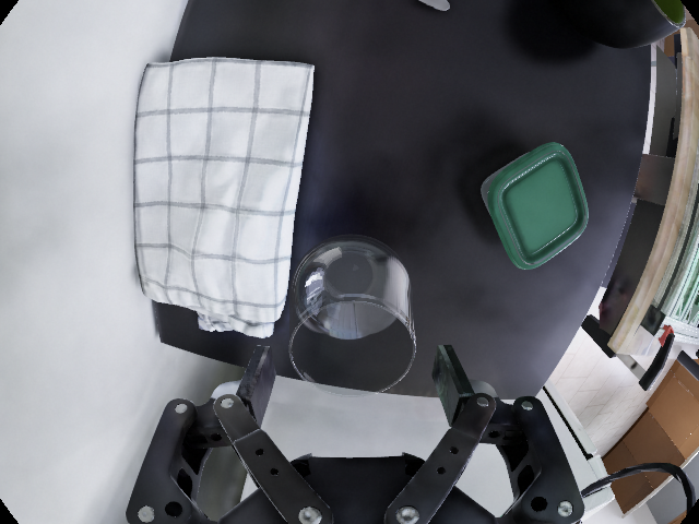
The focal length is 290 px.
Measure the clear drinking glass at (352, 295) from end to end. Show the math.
Actual span ≈ 10.5 cm
Opposite edges: (352, 234), (352, 397)
Span in the image = 397 - 234 = 163 px
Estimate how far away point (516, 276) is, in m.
0.253
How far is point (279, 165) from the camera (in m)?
0.202
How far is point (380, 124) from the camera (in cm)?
20.5
